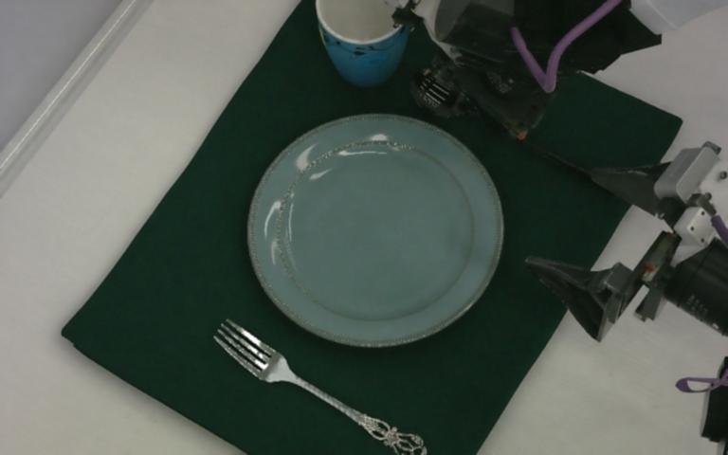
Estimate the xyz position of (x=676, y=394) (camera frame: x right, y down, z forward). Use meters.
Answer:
(0.262, 0.141, 1.361)

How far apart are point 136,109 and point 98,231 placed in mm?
126

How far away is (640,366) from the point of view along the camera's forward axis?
4.502 ft

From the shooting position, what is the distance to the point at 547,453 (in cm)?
134.4

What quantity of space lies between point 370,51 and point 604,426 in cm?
37.6

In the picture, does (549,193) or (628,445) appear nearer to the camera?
(628,445)

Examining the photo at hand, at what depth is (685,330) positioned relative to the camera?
1384 mm

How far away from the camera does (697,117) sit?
146.8 cm

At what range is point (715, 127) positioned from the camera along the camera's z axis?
1.46m

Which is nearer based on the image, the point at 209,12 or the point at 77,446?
the point at 77,446

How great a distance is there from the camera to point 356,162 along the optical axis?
1446 mm

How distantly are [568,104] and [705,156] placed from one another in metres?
0.41

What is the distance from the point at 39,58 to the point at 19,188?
12.1 centimetres

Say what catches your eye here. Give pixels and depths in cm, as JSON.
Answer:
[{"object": "light teal plate", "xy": [354, 187], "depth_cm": 143.7}, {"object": "silver fork", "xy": [275, 368], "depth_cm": 137.6}]

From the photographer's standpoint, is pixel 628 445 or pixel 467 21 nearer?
pixel 467 21

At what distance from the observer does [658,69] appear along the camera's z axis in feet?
4.89

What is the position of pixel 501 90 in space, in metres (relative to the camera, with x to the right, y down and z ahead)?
(0.114, -0.113, 1.334)

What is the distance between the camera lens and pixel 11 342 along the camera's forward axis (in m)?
1.40
